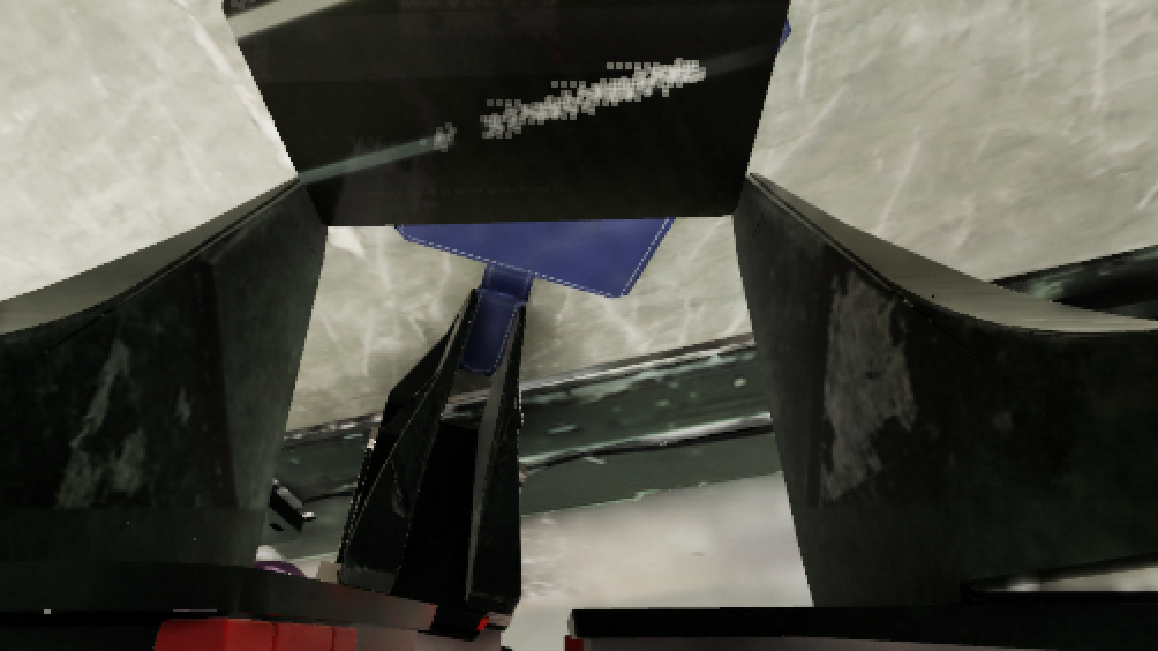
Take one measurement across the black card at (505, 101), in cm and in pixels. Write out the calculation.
Actual size ≈ 8.6 cm
Opposite edges: (268, 110), (767, 93)
Size in pixels = √((767 − 268)² + (110 − 93)²) = 499 px
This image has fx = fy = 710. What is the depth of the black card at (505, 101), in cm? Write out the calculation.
Depth = focal length × actual size / size in pixels = 710 × 8.6 / 499 = 12.2 cm
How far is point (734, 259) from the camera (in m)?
0.308
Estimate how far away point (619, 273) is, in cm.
31.1
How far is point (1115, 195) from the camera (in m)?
0.281
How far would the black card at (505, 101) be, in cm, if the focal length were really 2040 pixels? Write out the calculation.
Depth = focal length × actual size / size in pixels = 2040 × 8.6 / 499 = 35.2 cm
